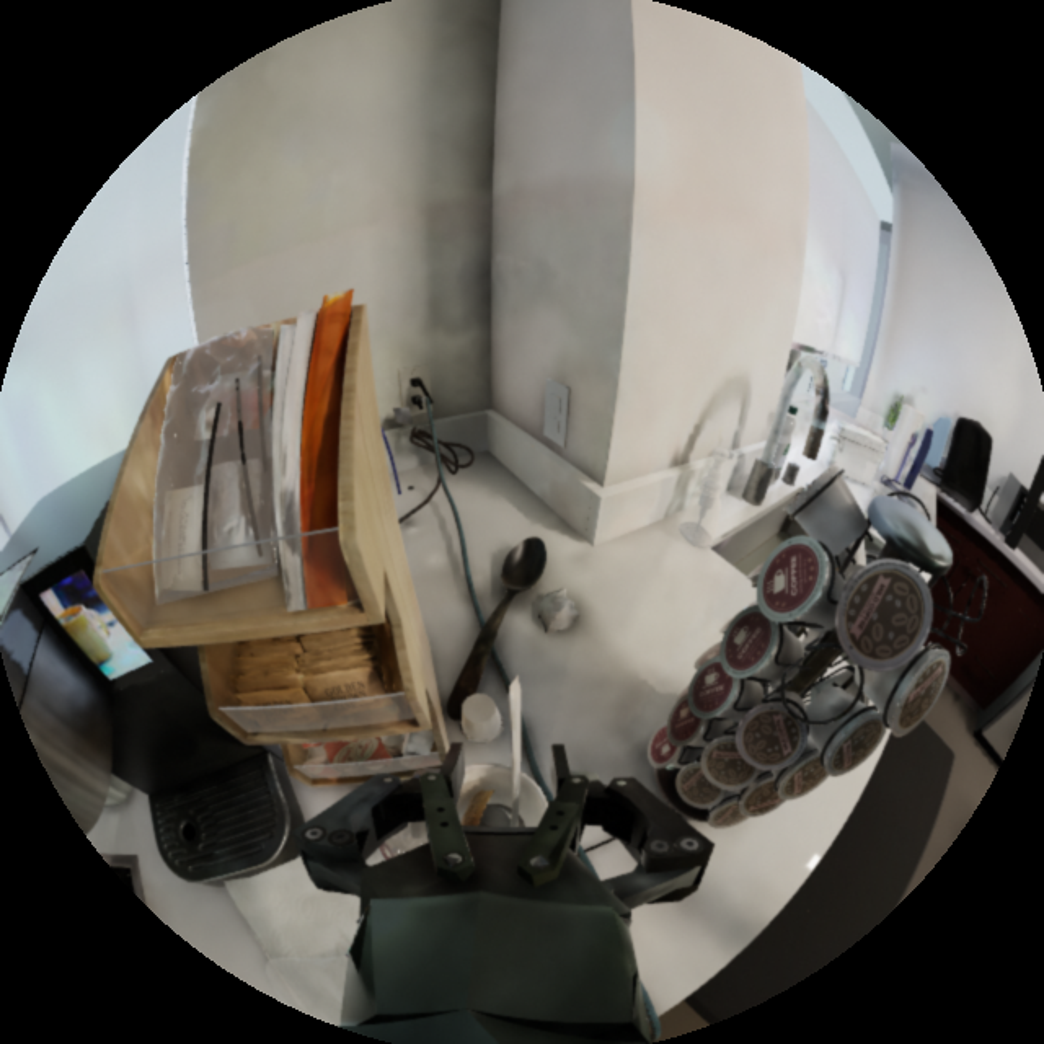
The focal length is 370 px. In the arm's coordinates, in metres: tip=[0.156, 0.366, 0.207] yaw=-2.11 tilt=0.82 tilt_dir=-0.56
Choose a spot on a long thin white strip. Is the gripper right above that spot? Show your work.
Long thin white strip: at (516, 721)
Going straight down, the gripper lands at: (509, 807)
Error right in the picture ≈ 0.005 m
Error up in the picture ≈ 0.033 m
Picture right, in the arm's axes = (cos(yaw), sin(yaw)) = (cos(-2.11), sin(-2.11)) = (-0.513, -0.858)
Picture up, in the arm's axes = (-sin(yaw), cos(yaw)) = (0.858, -0.513)
Move = error right × picture right + error up × picture up = 0.005 × (-0.513, -0.858) + 0.033 × (0.858, -0.513) = (0.026, -0.021) m
New position = tip + move = (0.156, 0.366) + (0.026, -0.021) = (0.182, 0.345) m
Distance to move = √(0.026² + (-0.021)²) = 0.033 m
Lined up (within 0.02 m)? 0.033 ≥ 0.02, so no
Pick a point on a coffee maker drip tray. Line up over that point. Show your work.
Coffee maker drip tray: at (240, 816)
Going straight down, the gripper lands at: (509, 807)
Error right in the picture ≈ -0.269 m
Error up in the picture ≈ -0.071 m
Picture right, in the arm's axes = (cos(yaw), sin(yaw)) = (cos(-2.11), sin(-2.11)) = (-0.513, -0.858)
Picture up, in the arm's axes = (-sin(yaw), cos(yaw)) = (0.858, -0.513)
Move = error right × picture right + error up × picture up = -0.269 × (-0.513, -0.858) + (-0.071) × (0.858, -0.513) = (0.077, 0.267) m
New position = tip + move = (0.156, 0.366) + (0.077, 0.267) = (0.233, 0.633) m
Distance to move = √(0.077² + 0.267²) = 0.278 m
Already lined up (within 0.02 m)? 0.278 ≥ 0.02, so no
